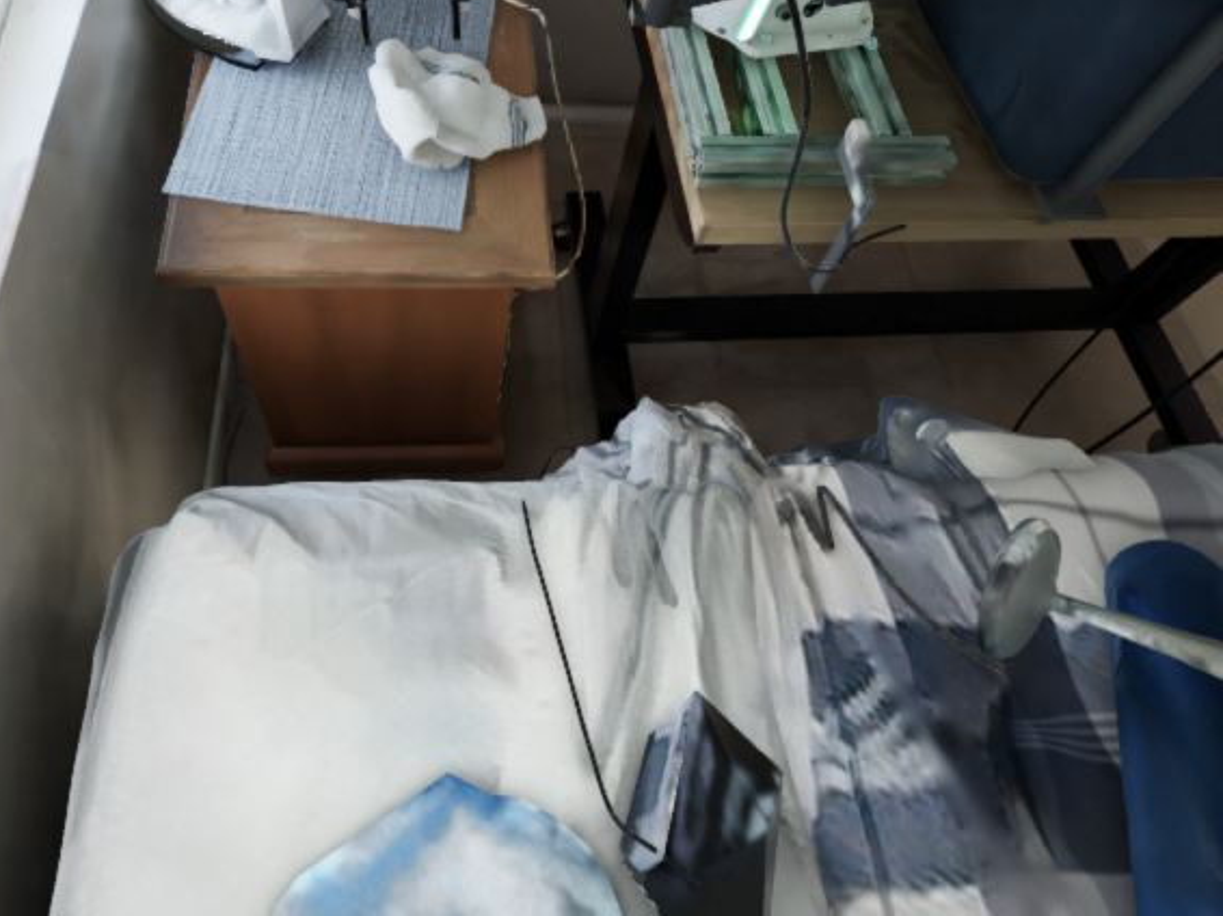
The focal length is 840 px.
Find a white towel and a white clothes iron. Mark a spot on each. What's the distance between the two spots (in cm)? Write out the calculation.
White towel: at (454, 117), depth ≈ 94.9 cm
White clothes iron: at (236, 7), depth ≈ 100.6 cm
Gap in the image plane ≈ 30.6 cm
Depth gap = 100.6 − 94.9 = 5.7 cm
Distance = √(gap in the image plane² + depth gap²) = √(30.6² + 5.7²) = 31.1 cm
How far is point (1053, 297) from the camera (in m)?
1.653
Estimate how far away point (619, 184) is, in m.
1.257
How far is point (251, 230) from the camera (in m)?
0.911
